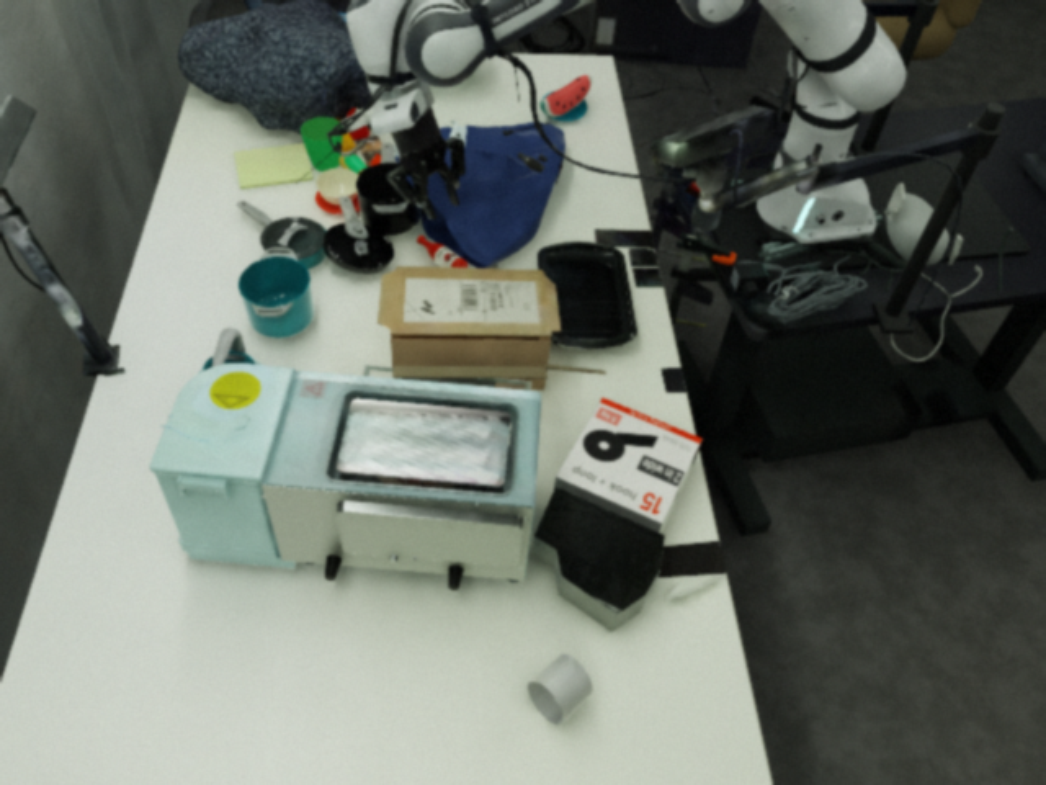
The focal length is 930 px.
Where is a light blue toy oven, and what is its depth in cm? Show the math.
Location: (234, 481)
Endpoints: (152, 457), (535, 487)
Size in pixels = sqrt((535 - 152)^2 + (487 - 457)^2) = 384 px
Physical size: about 44.7 cm
Distance = focal length * physical size / size in pixels = 930 * 44.7 / 384 = 108.3 cm
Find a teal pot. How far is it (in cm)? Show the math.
Location: (283, 306)
Endpoints: (264, 250), (290, 336)
Size in pixels = sqrt((290 - 264)^2 + (336 - 250)^2) = 90 px
Physical size: about 14.7 cm
Distance = focal length * physical size / size in pixels = 930 * 14.7 / 90 = 151.9 cm
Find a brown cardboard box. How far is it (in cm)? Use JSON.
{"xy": [456, 311], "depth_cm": 139.2}
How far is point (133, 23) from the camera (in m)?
2.529
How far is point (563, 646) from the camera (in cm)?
118.7
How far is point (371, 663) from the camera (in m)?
1.158
